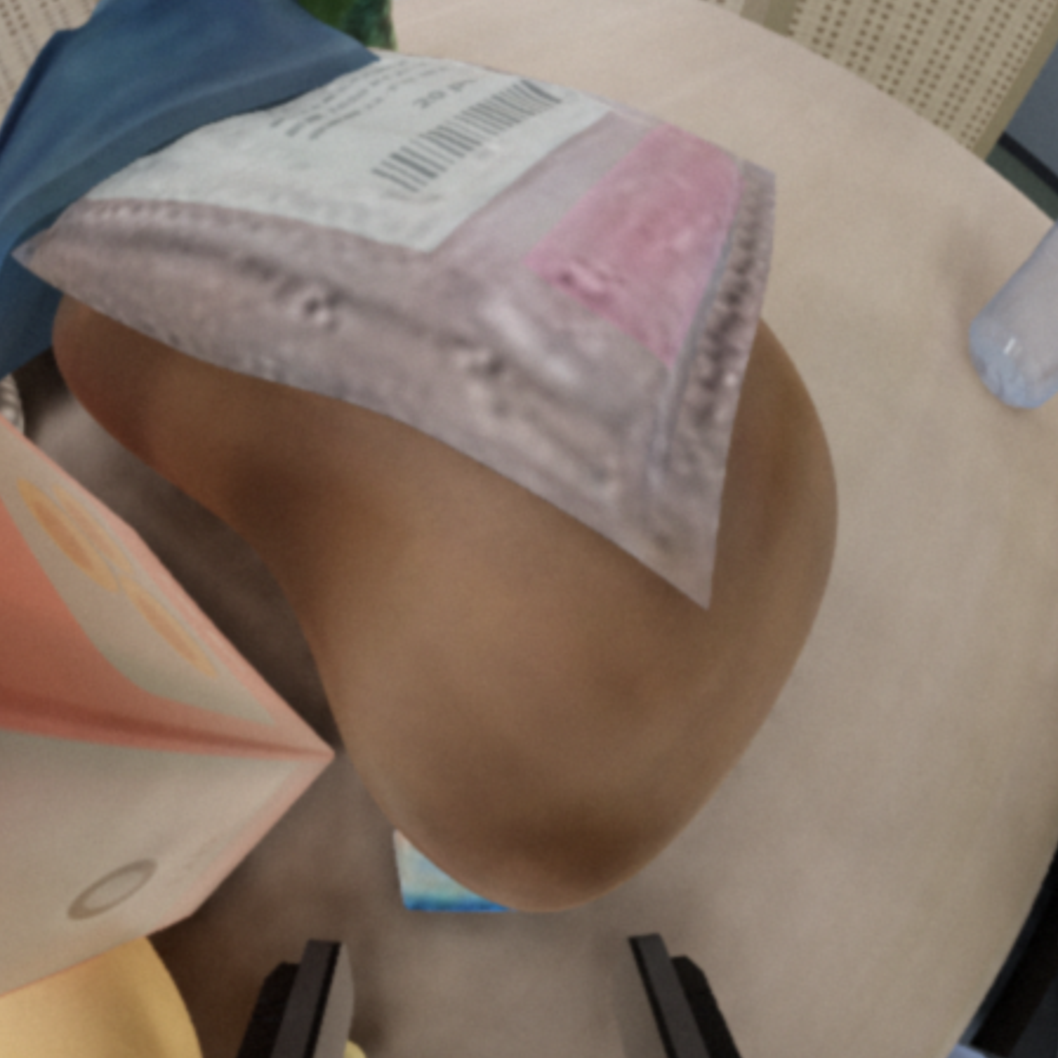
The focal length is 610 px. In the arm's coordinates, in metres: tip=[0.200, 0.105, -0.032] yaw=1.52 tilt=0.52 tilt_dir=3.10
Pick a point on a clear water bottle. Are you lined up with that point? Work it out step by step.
Clear water bottle: pixel (1016, 328)
Going straight down, the gripper lands at: (479, 931)
Offset right in the image ≈ 0.222 m
Offset up in the image ≈ 0.189 m
Image right, in the arm's axes = (cos(yaw), sin(yaw)) = (cos(1.52), sin(1.52)) = (0.051, 0.999)
Image up, in the arm's axes = (-sin(yaw), cos(yaw)) = (-0.999, 0.051)
Move = offset right × image right + offset up × image up = 0.222 × (0.051, 0.999) + 0.189 × (-0.999, 0.051) = (-0.177, 0.231) m
New position = tip + move = (0.200, 0.105) + (-0.177, 0.231) = (0.023, 0.336) m
Distance to move = √((-0.177)² + 0.231²) = 0.291 m
Lined up (within 0.02 m)? 0.291 ≥ 0.02, so no
